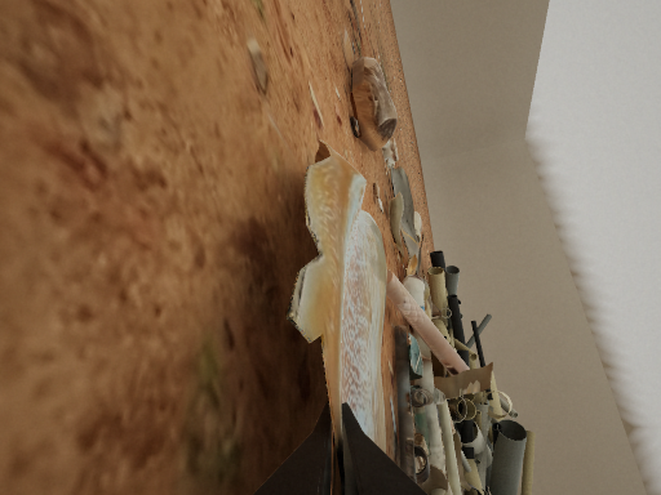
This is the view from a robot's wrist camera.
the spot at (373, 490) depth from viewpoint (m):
0.099
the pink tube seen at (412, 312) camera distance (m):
0.574
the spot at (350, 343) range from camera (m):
0.271
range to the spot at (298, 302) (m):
0.124
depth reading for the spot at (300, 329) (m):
0.120
